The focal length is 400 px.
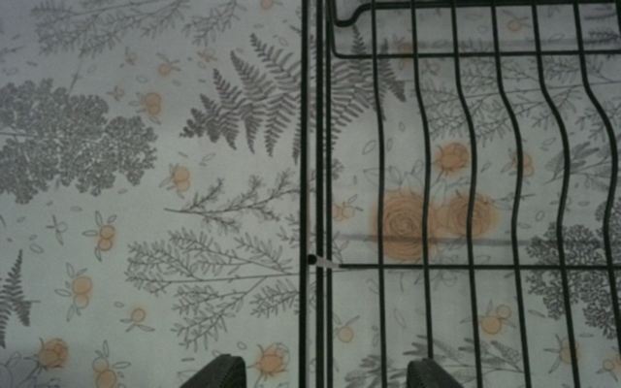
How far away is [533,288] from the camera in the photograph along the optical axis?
0.809ft

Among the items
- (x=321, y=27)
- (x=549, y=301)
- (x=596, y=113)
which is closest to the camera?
(x=321, y=27)

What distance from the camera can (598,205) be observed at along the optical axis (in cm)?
25.4

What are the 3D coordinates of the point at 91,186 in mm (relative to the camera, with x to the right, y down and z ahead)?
(-149, -5, 273)

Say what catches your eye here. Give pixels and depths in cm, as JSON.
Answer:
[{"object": "black wire dish rack", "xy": [329, 25], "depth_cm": 22.0}]

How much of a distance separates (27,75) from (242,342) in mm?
246

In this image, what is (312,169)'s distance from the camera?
26.8 cm

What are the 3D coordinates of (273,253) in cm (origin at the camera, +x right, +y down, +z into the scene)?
(-2.4, 3.9, 25.8)

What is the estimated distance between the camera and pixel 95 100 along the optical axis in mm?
285

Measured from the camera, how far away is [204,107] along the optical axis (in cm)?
28.0

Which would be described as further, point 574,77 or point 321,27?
point 574,77

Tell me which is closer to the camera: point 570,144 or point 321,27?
point 321,27

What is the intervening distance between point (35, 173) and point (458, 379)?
308 millimetres

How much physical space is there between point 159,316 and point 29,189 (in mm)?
128

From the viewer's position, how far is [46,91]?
0.288 meters

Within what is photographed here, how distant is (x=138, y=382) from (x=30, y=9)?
282 millimetres

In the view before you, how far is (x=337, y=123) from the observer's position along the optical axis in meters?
0.273

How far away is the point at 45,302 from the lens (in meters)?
0.259
